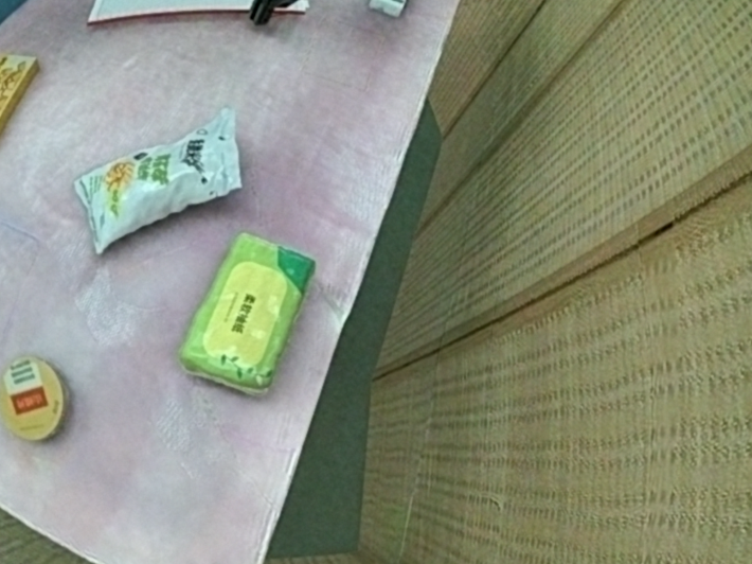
[request] How wide is the green tissue pack located at [257, 272] from the gripper's point of view (centimetres)?
[reply] Around 8.0 centimetres.
[request] need distance the round yellow tin located at [40, 397] to the green tissue pack located at [257, 272]
Give it in centimetres.
[reply] Around 25.0 centimetres.
[request] Camera-to-green tissue pack located at [257, 272] range (centimetres)?
[reply] Around 38.2 centimetres.
